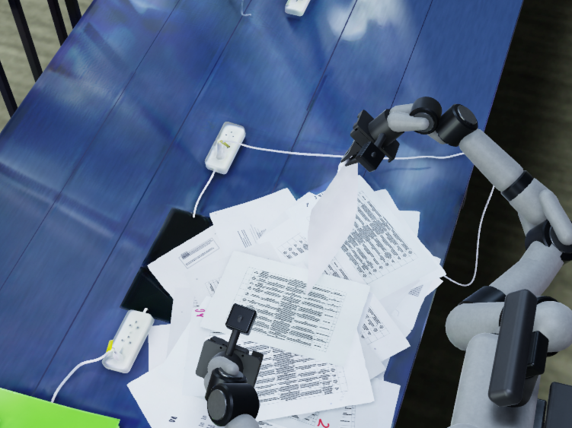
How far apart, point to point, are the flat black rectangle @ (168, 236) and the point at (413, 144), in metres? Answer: around 0.66 metres
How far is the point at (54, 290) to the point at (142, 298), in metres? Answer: around 0.21 metres
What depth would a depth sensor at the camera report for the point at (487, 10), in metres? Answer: around 2.78 metres
